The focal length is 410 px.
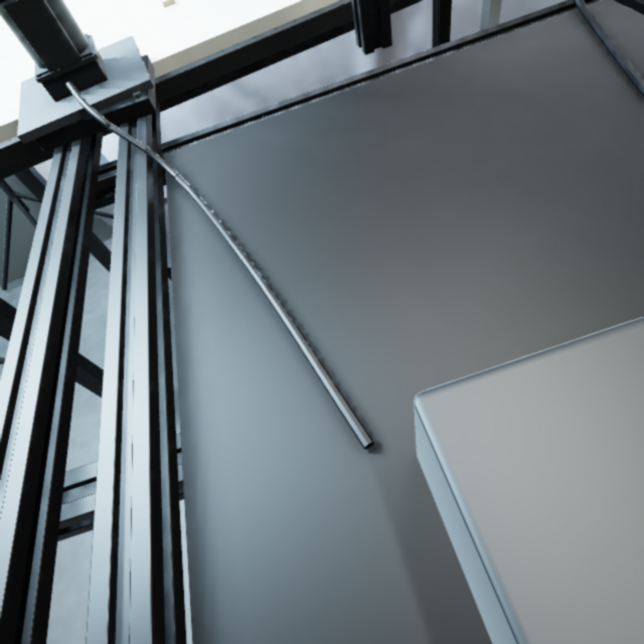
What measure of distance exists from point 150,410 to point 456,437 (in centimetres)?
16.6

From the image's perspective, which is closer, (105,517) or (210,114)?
(105,517)

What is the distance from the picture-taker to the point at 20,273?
1.533 m

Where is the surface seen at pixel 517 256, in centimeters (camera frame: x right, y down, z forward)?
(12.6, -4.2, 26.3)

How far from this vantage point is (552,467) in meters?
0.131

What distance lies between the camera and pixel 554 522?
0.404 ft

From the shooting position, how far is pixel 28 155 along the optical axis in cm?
50.9

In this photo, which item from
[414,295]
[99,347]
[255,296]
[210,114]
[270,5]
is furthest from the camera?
[210,114]

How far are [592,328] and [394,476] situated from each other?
136 millimetres

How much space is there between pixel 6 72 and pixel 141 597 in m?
0.733

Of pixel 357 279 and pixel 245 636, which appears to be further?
pixel 357 279

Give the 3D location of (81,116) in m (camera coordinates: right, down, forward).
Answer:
(-0.240, -0.205, 0.409)

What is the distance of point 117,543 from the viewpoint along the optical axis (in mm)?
195

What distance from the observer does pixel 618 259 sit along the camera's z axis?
24.7 centimetres

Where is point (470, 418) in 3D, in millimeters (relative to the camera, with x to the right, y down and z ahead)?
(52, 34, 145)

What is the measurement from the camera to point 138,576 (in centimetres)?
18.2

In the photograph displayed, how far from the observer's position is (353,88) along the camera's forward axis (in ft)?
1.370

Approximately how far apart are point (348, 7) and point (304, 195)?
0.353 metres

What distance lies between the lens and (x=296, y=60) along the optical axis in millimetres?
1347

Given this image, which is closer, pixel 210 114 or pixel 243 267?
pixel 243 267

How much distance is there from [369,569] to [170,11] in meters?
0.729

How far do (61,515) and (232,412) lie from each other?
4.45 inches

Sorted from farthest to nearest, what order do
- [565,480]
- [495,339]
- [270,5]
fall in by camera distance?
[270,5], [495,339], [565,480]
